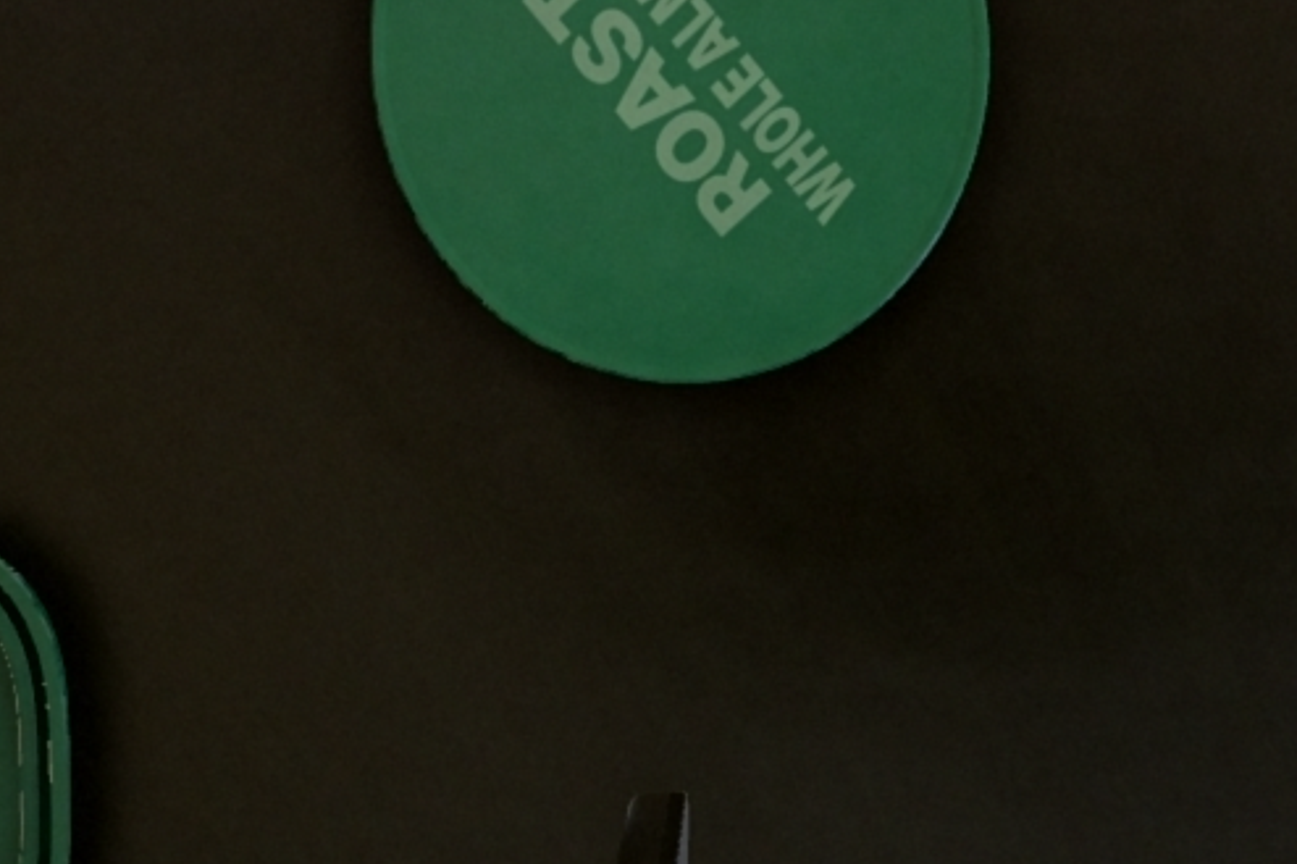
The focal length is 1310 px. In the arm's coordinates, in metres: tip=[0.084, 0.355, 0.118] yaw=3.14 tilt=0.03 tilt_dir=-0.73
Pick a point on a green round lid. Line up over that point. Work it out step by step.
Green round lid: at (757, 24)
Where the gripper would land: (977, 676)
Offset right in the image ~ -0.038 m
Offset up in the image ~ 0.098 m
Image right, in the arm's axes = (cos(yaw), sin(yaw)) = (cos(3.14), sin(3.14)) = (-1.000, 0.002)
Image up, in the arm's axes = (-sin(yaw), cos(yaw)) = (-0.002, -1.000)
Move = offset right * image right + offset up * image up = -0.038 * (-1.000, 0.002) + 0.098 * (-0.002, -1.000) = (0.038, -0.098) m
Goal = tip + move = (0.084, 0.355) + (0.038, -0.098) = (0.122, 0.257) m
Distance to move = sqrt(0.038**2 + (-0.098)**2) = 0.105 m
Lined up before moving (within 0.02 m)? 0.105 >= 0.02, so no
